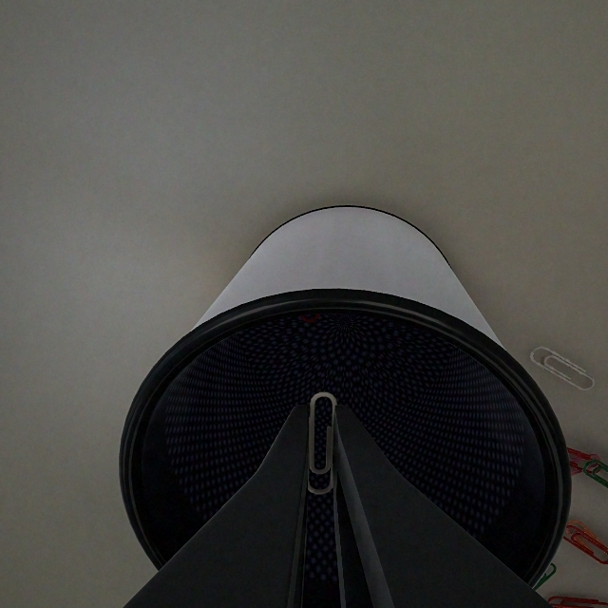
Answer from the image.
**Question:** How far is the red paper clip seen at (598, 544) from the tool's pointing line, up or down, in the wrist camera image? [cm] Just the number. Count down as positive.
**Answer:** 10.3

**Question:** How far would the fingers have to move in a straight line to touch the white paper clip seen at (582, 372)? [cm] Just the number.
**Answer:** 11.7

**Question:** Check whether the red paper clip seen at (598, 544) lies right of the TCP.
**Answer:** Yes.

**Question:** fingertips to the red paper clip seen at (598, 544), forward component along the gripper's axis only? [cm] Just the number.
**Answer:** 4.3

